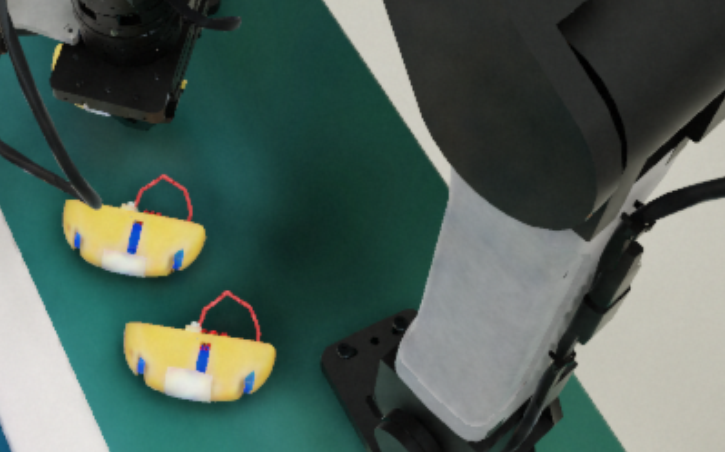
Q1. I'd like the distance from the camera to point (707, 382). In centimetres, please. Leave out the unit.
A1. 150.5

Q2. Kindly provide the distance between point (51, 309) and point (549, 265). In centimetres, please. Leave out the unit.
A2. 38.8

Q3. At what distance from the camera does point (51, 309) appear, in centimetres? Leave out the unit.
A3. 65.0

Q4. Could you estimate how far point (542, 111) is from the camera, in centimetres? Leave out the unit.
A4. 27.2

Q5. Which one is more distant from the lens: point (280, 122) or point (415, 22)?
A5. point (280, 122)

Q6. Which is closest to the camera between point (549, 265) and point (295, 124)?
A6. point (549, 265)

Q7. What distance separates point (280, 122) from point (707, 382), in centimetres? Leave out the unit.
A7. 96.9

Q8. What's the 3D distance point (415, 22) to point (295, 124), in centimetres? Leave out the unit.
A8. 44.6

